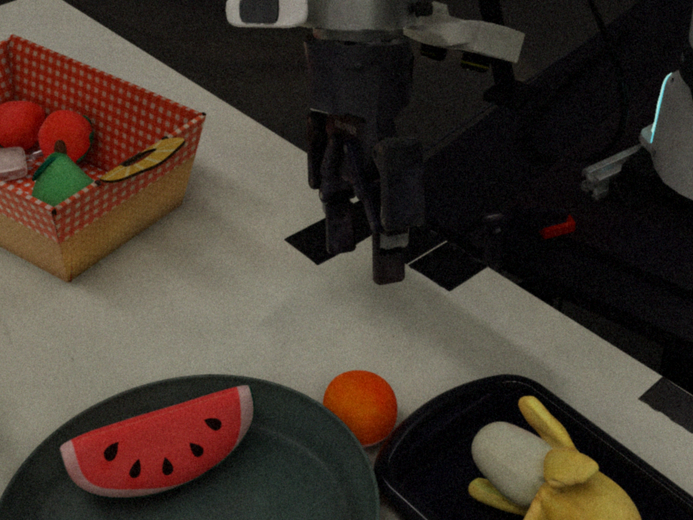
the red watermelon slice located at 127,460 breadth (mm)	55
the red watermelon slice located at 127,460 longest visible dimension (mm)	125
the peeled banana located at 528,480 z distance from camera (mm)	760
